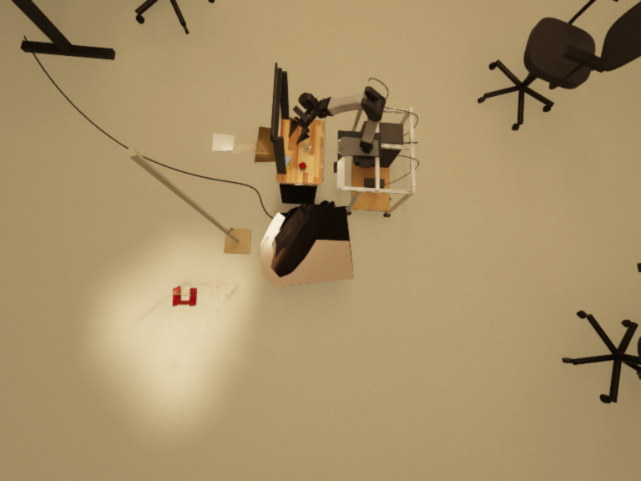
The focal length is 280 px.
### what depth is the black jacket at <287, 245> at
Its depth is about 1.51 meters.

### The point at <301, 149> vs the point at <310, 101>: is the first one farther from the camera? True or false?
true

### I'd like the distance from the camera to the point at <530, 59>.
Maybe 1.92 meters.

